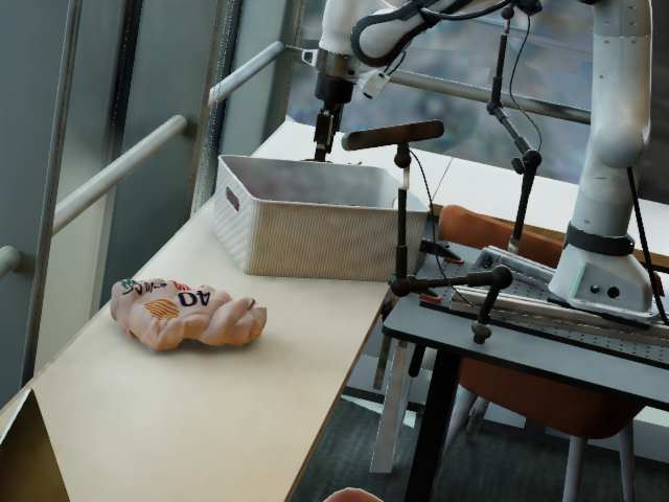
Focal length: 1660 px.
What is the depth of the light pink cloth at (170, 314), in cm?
288.4
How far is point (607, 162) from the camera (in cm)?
309.2
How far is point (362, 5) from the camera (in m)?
3.220
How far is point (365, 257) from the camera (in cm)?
332.1
